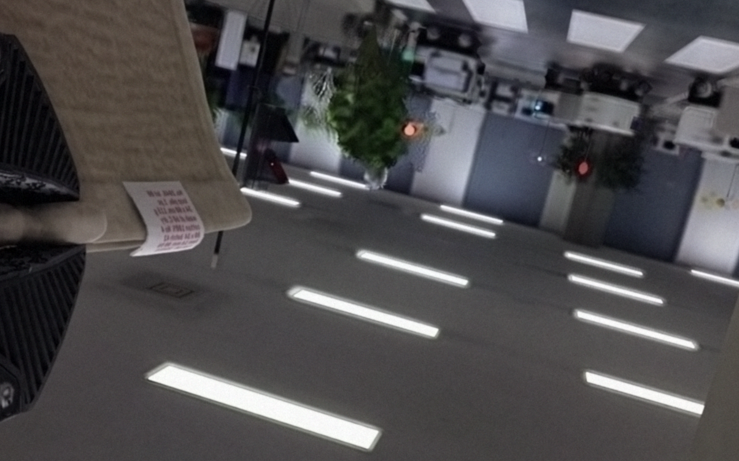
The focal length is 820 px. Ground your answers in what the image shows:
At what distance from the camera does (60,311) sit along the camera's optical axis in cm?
17.6

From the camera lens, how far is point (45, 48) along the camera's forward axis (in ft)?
0.751

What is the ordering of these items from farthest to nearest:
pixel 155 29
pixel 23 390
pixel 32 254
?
pixel 155 29, pixel 32 254, pixel 23 390

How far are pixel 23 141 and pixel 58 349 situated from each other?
1.76 inches

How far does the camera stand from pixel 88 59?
0.803 ft

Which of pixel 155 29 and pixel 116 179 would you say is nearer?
pixel 116 179

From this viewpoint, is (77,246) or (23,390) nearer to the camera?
(23,390)

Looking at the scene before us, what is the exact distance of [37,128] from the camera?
0.171 m

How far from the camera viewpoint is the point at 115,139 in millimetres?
244

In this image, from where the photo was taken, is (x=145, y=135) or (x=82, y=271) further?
(x=145, y=135)

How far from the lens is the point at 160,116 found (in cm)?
26.8

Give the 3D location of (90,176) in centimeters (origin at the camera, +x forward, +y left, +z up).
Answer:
(22.5, 7.7, 1.5)

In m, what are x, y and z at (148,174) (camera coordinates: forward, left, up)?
(0.252, 0.068, 0.017)

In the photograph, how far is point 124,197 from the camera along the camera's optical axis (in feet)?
0.779

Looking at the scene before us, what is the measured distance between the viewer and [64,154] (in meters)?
0.184

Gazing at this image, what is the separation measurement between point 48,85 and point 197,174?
6.1 cm

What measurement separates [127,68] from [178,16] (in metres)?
0.041

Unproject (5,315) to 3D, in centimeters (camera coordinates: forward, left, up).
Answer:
(15.1, 6.7, -1.6)

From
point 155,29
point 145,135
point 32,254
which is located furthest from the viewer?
point 155,29

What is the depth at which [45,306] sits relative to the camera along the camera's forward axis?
169 millimetres

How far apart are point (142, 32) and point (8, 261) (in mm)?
127
